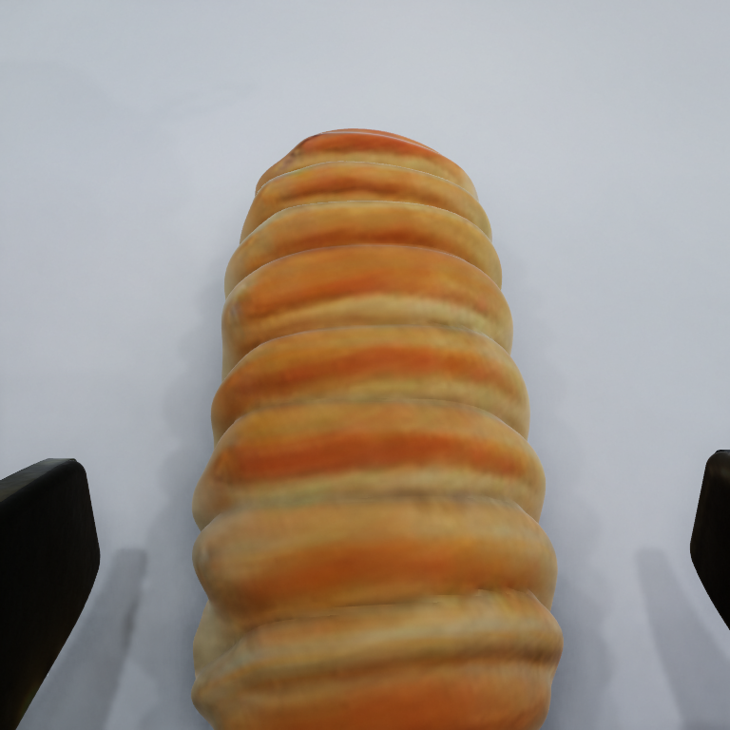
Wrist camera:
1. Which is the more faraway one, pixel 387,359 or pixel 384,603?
pixel 387,359
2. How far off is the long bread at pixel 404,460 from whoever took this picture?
10.1 centimeters
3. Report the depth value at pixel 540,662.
9.7 centimeters
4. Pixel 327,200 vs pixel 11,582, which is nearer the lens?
pixel 11,582
